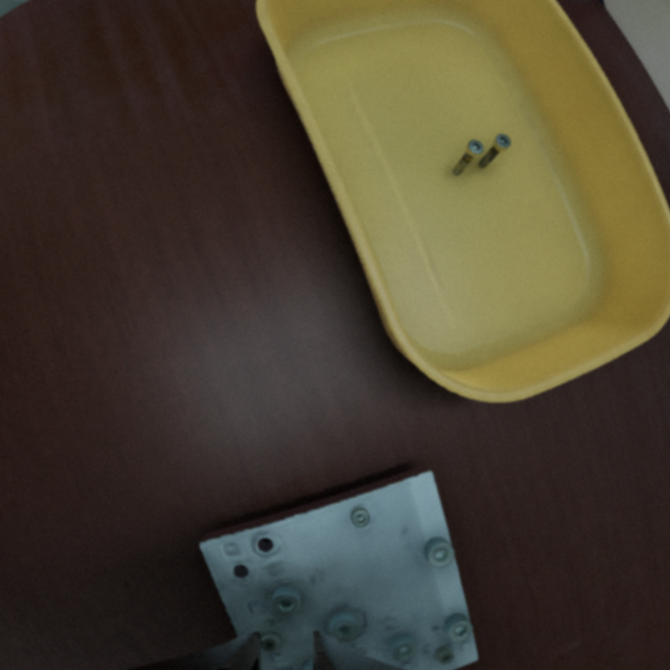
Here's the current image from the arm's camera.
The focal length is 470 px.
(1) Estimate, in the real 3D scene, the distance from the surface at [621, 662] to the yellow plastic storage box located at [544, 270]. (in millimetres)
Solution: ~281 mm
(2) How much distance lies between the surface at [32, 242] and the surface at [490, 79], point to point (millimetres)?
Solution: ~288 mm
(3) Let me know the depth of the yellow plastic storage box located at [544, 270]. (in millimetres)
Solution: ~247 mm
(4) What depth does the camera see the surface at [523, 565] at (millimetres)?
Solution: ~237 mm
